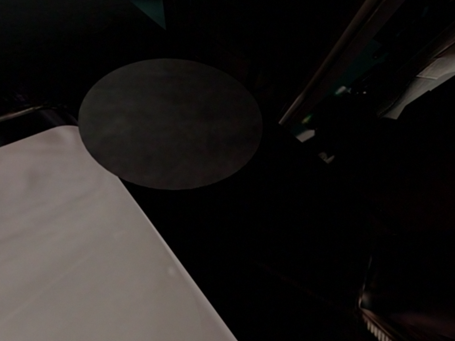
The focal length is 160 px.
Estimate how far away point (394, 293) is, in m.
0.07
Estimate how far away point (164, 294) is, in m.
0.18
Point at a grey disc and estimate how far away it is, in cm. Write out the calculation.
Pixel: (175, 109)
Opposite edges: (78, 124), (263, 124)
Size in pixels = 263 - 78 = 185 px
Actual size ≈ 7.3 cm
Distance from the camera = focal length × actual size / size in pixels = 160 × 7.3 / 185 = 6.3 cm
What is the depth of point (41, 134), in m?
0.10
